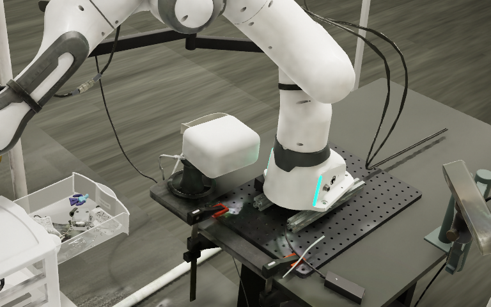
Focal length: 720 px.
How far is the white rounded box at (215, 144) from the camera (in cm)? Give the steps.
Physical span ≈ 17.7 cm
Edges: (182, 137), (258, 155)
Apparent span = √((258 − 182)² + (155 − 137)²) = 78 px
Depth = focal length × physical span ÷ apparent span = 720 × 17.7 ÷ 78 = 163.4 cm
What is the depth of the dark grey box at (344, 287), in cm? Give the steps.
Physical span ≈ 8.4 cm
Edges: (325, 278), (363, 297)
Apparent span = √((363 − 325)² + (297 − 278)²) = 42 px
Depth = focal length × physical span ÷ apparent span = 720 × 8.4 ÷ 42 = 144.0 cm
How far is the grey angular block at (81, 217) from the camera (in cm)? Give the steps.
Physical span ≈ 3.6 cm
Edges: (72, 217), (91, 217)
Apparent span = 91 − 72 = 19 px
Depth = focal length × physical span ÷ apparent span = 720 × 3.6 ÷ 19 = 136.4 cm
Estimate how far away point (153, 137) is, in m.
3.243
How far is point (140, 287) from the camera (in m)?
2.453
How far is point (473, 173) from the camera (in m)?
1.883
